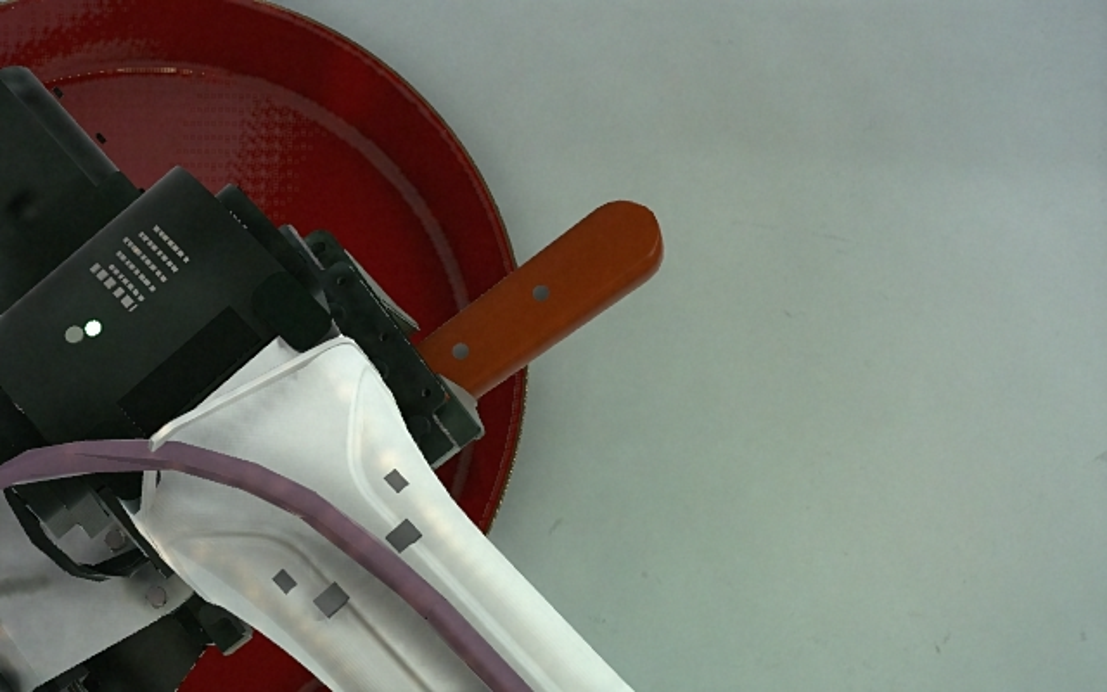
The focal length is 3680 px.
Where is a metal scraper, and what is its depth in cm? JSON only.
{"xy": [476, 339], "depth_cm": 112.1}
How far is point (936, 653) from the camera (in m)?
1.23
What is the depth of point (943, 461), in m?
1.25
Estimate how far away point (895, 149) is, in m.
1.29
